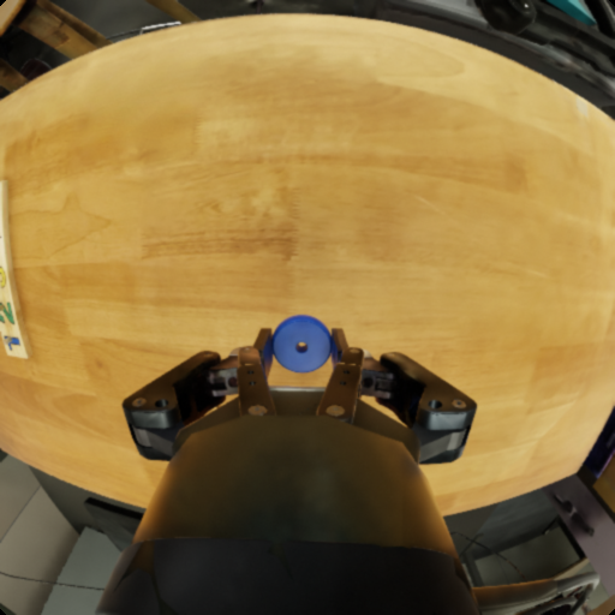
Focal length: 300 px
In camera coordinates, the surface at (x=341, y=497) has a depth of 4 cm.
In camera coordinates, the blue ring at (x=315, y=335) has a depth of 18 cm.
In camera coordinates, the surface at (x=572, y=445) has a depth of 32 cm.
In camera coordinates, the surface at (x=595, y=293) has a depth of 24 cm.
